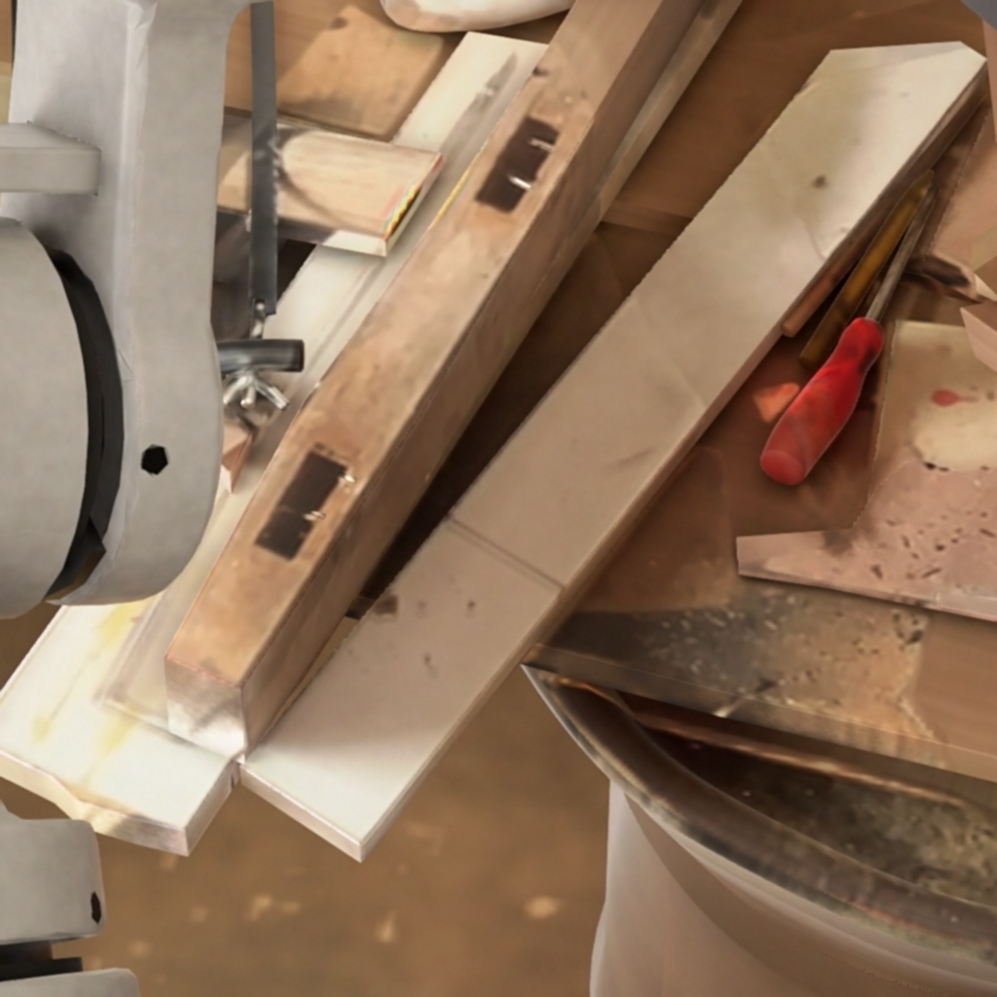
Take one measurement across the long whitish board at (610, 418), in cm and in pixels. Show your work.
True size ≈ 5.8 cm
Endpoints: (559, 378), (674, 469)
Apparent size = sqrt((674 - 559)^2 + (469 - 378)^2) = 147 px
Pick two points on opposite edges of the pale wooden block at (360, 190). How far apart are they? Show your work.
True size ≈ 6.0 cm
Endpoints: (277, 190), (427, 190)
Apparent size = 427 - 277 = 150 px
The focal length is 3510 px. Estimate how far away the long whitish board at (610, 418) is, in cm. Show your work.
Depth = focal length * true size / apparent size = 3510 * 5.8 / 147 = 138.5 cm
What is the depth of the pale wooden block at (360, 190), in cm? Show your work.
Depth = focal length * true size / apparent size = 3510 * 6.0 / 150 = 140.4 cm
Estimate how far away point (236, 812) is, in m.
2.374
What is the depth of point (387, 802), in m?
1.258
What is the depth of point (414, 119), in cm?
143.0
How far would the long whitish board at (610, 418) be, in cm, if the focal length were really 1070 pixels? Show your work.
Depth = focal length * true size / apparent size = 1070 * 5.8 / 147 = 42.2 cm
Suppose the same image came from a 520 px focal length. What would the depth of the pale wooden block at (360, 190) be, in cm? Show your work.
Depth = focal length * true size / apparent size = 520 * 6.0 / 150 = 20.8 cm
